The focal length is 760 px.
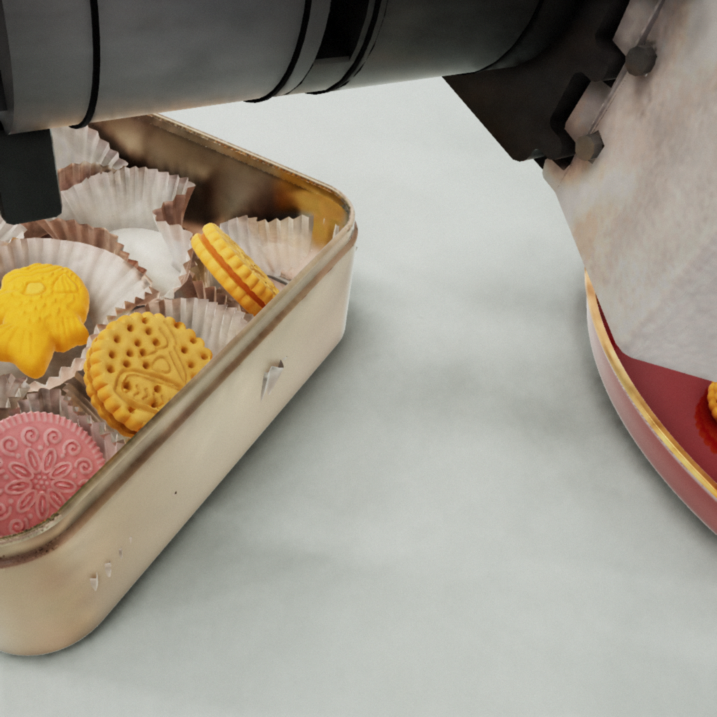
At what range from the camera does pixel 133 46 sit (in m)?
0.11

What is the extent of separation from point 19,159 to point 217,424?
0.420 ft

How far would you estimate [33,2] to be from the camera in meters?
0.10

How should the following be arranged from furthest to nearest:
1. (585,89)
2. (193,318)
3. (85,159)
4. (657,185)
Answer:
(85,159) > (193,318) > (585,89) > (657,185)

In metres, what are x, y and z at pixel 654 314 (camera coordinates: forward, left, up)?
(0.135, -0.053, 0.008)

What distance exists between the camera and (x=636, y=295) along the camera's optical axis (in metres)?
0.14

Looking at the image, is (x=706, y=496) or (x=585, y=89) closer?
(x=585, y=89)

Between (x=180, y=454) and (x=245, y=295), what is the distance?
0.254 ft

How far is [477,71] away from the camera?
0.524 ft

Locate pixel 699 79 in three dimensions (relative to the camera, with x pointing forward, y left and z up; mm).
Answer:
(125, -56, 46)

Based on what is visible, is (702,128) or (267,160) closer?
(702,128)

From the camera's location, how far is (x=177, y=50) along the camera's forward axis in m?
0.11

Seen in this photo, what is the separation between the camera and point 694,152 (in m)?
0.13

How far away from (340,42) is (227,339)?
0.556ft

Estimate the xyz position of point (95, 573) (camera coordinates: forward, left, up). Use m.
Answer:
(0.209, 0.072, -0.059)

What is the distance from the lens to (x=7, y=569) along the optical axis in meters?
0.18

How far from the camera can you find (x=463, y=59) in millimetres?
147

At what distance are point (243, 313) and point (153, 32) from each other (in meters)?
0.18

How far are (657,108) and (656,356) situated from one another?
45 millimetres

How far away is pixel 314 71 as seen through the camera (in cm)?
13.1

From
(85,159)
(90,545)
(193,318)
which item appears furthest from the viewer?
(85,159)

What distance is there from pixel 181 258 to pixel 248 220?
34 millimetres

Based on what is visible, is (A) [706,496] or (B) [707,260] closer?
(B) [707,260]
